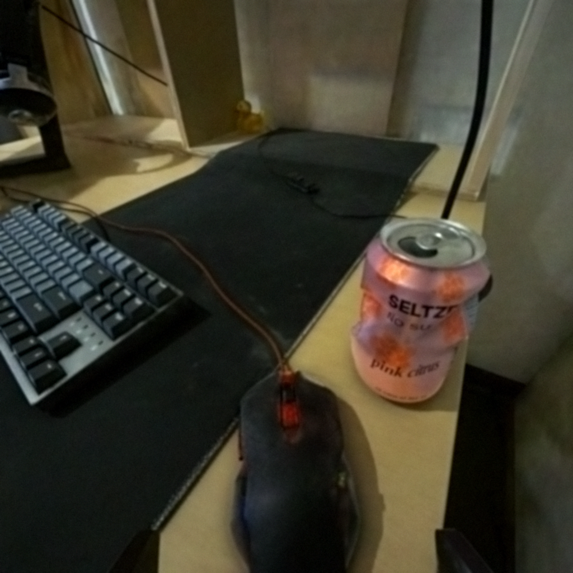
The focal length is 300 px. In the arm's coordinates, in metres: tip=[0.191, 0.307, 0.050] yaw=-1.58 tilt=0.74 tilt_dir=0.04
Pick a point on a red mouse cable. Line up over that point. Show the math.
Red mouse cable: at (197, 262)
Where the gripper would land: (298, 558)
Error right in the picture ≈ -0.110 m
Error up in the picture ≈ 0.260 m
Picture right, in the arm's axes = (cos(yaw), sin(yaw)) = (cos(-1.58), sin(-1.58)) = (-0.009, -1.000)
Picture up, in the arm's axes = (-sin(yaw), cos(yaw)) = (1.000, -0.009)
Move = error right · picture right + error up · picture up = -0.110 · (-0.009, -1.000) + 0.260 · (1.000, -0.009) = (0.261, 0.108) m
Goal = tip + move = (0.191, 0.307) + (0.261, 0.108) = (0.452, 0.415) m
Distance to move = √(0.261² + 0.108²) = 0.282 m
Lined up to begin with (within 0.02 m)? 0.282 ≥ 0.02, so no
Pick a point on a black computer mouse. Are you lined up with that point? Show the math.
Black computer mouse: at (296, 413)
Where the gripper would land: (298, 558)
Error right in the picture ≈ 0.001 m
Error up in the picture ≈ 0.067 m
Picture right, in the arm's axes = (cos(yaw), sin(yaw)) = (cos(-1.58), sin(-1.58)) = (-0.009, -1.000)
Picture up, in the arm's axes = (-sin(yaw), cos(yaw)) = (1.000, -0.009)
Move = error right · picture right + error up · picture up = 0.001 · (-0.009, -1.000) + 0.067 · (1.000, -0.009) = (0.067, -0.002) m
Goal = tip + move = (0.191, 0.307) + (0.067, -0.002) = (0.258, 0.305) m
Distance to move = √(0.067² + (-0.002)²) = 0.067 m
Lined up (within 0.02 m)? 0.067 ≥ 0.02, so no
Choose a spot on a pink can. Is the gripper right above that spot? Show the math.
Pink can: at (416, 308)
Where the gripper would land: (298, 558)
Error right in the picture ≈ 0.065 m
Error up in the picture ≈ 0.088 m
Picture right, in the arm's axes = (cos(yaw), sin(yaw)) = (cos(-1.58), sin(-1.58)) = (-0.009, -1.000)
Picture up, in the arm's axes = (-sin(yaw), cos(yaw)) = (1.000, -0.009)
Move = error right · picture right + error up · picture up = 0.065 · (-0.009, -1.000) + 0.088 · (1.000, -0.009) = (0.087, -0.066) m
Goal = tip + move = (0.191, 0.307) + (0.087, -0.066) = (0.278, 0.241) m
Distance to move = √(0.087² + (-0.066)²) = 0.109 m
Lined up (within 0.02 m)? 0.109 ≥ 0.02, so no
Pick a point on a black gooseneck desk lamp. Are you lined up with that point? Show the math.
Black gooseneck desk lamp: at (484, 60)
Where the gripper would land: (298, 558)
Error right in the picture ≈ 0.133 m
Error up in the picture ≈ 0.225 m
Picture right, in the arm's axes = (cos(yaw), sin(yaw)) = (cos(-1.58), sin(-1.58)) = (-0.009, -1.000)
Picture up, in the arm's axes = (-sin(yaw), cos(yaw)) = (1.000, -0.009)
Move = error right · picture right + error up · picture up = 0.133 · (-0.009, -1.000) + 0.225 · (1.000, -0.009) = (0.224, -0.135) m
Goal = tip + move = (0.191, 0.307) + (0.224, -0.135) = (0.415, 0.172) m
Distance to move = √(0.224² + (-0.135)²) = 0.262 m
Lined up (within 0.02 m)? 0.262 ≥ 0.02, so no
